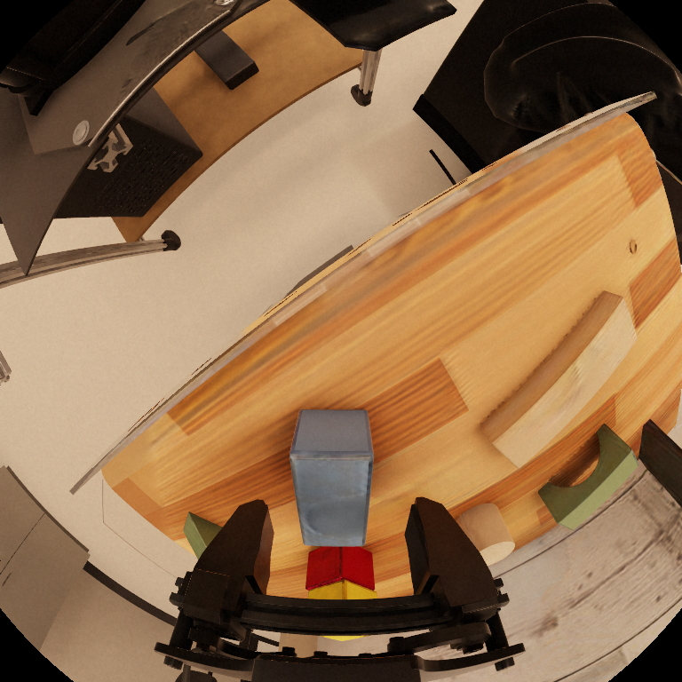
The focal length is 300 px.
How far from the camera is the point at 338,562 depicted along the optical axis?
135mm

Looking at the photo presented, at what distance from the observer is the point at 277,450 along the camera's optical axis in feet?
0.42

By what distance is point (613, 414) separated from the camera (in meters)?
0.12

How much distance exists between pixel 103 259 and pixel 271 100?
1.209 feet

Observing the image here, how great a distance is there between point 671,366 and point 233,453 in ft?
0.94

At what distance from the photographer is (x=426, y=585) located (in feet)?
0.21

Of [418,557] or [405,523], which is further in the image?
[405,523]

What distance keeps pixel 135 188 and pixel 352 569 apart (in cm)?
50.3

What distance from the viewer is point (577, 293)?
4.02 inches

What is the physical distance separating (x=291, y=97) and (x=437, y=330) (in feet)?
1.56

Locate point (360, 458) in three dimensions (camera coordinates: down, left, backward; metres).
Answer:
(0.038, -0.006, -0.092)

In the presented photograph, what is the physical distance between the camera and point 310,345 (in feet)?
0.36

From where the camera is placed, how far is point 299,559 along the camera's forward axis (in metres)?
0.16

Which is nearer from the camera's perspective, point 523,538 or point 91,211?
point 523,538

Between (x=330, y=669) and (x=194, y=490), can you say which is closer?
(x=330, y=669)

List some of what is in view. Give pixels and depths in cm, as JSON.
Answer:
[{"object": "natural wood plank", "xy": [573, 372], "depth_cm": 9.9}, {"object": "green arch block", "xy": [590, 493], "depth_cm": 10.9}, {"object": "blue block", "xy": [327, 463], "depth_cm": 9.3}, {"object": "red cube", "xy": [358, 562], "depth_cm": 14.2}]

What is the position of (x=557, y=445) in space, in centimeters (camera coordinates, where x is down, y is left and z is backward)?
(5.9, -12.2, -13.1)

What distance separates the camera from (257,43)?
1.040ft
